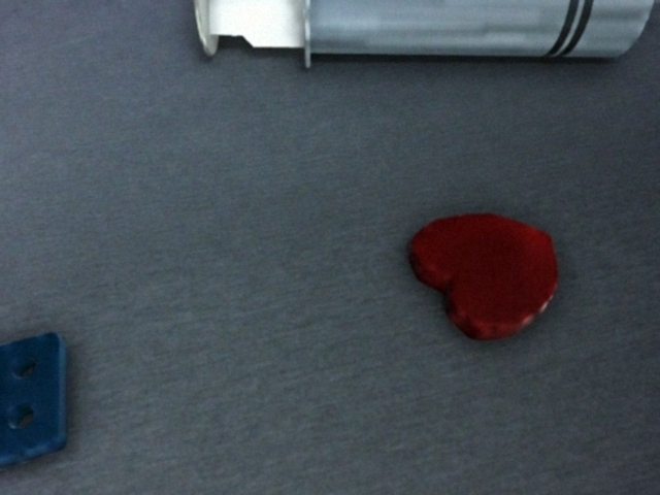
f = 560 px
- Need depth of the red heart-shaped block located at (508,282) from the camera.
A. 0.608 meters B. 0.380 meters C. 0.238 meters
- C.
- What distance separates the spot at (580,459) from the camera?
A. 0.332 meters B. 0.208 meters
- B.
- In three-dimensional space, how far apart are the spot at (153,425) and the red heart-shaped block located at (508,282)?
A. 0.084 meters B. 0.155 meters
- B.
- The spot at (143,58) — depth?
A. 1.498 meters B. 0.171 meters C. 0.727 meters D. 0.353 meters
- D.
